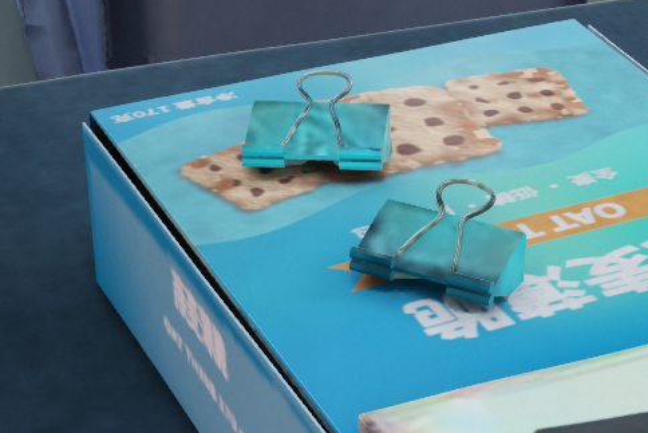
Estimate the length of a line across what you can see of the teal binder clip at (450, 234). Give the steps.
Physical span ≈ 3.3 cm
Edges: (376, 215), (524, 254)
Span in pixels = √((524 - 376)² + (254 - 215)²) = 153 px
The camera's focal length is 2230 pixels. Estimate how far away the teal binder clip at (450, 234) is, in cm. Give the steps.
Distance = focal length · physical span / span in pixels = 2230 · 3.3 / 153 = 48.1 cm
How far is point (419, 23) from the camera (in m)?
0.90
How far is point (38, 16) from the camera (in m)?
0.92
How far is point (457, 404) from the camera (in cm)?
41.5
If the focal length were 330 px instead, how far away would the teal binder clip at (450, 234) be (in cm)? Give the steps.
Distance = focal length · physical span / span in pixels = 330 · 3.3 / 153 = 7.1 cm
